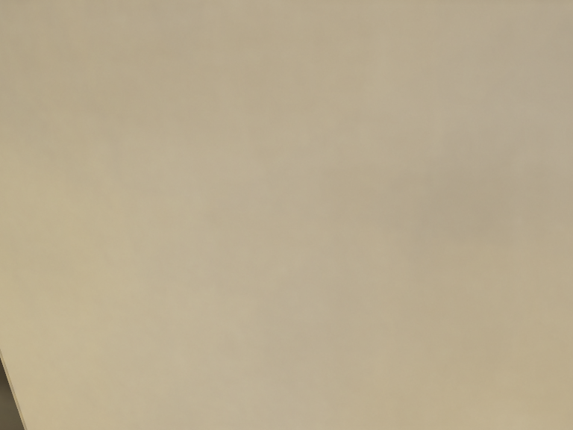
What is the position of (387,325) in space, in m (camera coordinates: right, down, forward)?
(0.016, 0.018, 0.119)

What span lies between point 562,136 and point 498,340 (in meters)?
0.035

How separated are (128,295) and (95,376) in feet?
0.088

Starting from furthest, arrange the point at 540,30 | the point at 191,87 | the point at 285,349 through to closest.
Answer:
1. the point at 285,349
2. the point at 191,87
3. the point at 540,30

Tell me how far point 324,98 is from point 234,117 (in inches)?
0.58

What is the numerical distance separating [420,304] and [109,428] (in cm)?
8.1

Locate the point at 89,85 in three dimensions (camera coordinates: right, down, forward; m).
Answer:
(-0.030, -0.020, 0.115)

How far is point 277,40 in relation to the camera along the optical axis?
0.329ft

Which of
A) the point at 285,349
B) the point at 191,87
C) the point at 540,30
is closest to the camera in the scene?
the point at 540,30

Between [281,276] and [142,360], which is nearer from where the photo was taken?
[281,276]

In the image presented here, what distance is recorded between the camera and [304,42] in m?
0.099

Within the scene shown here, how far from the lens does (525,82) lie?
92mm

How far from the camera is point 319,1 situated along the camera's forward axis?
95mm

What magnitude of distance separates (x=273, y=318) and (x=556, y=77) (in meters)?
0.061

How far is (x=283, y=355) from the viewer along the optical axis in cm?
13.1

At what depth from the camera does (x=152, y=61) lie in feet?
0.357

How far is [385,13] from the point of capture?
0.306 feet

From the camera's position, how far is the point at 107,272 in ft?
0.445

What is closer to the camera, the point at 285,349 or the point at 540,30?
the point at 540,30

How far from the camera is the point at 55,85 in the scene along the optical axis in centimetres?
11.7

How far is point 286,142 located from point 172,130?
0.061 ft

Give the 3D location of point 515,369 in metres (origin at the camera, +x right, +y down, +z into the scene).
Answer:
(0.035, 0.024, 0.115)

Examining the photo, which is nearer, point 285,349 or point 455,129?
point 455,129
